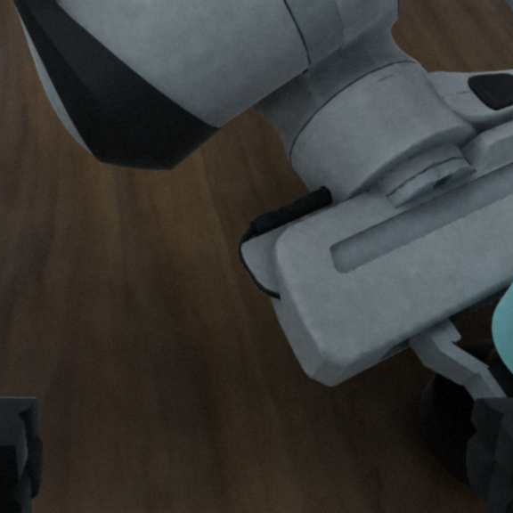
Q: Right or left: which way to slide the gripper toward the surface at (135, 274)?
A: Left.
Q: How far must the fingertips go to be at the surface at (446, 234)?
A: 0.261 m.
Q: how far ahead of the gripper tips is the surface at (200, 279) along its axis
A: 0.342 m.
Q: distance from camera to the surface at (135, 274)?
A: 0.492 m.
Q: Work out how far left or right the surface at (200, 279) is from the claw.
A: Left 0.006 m.
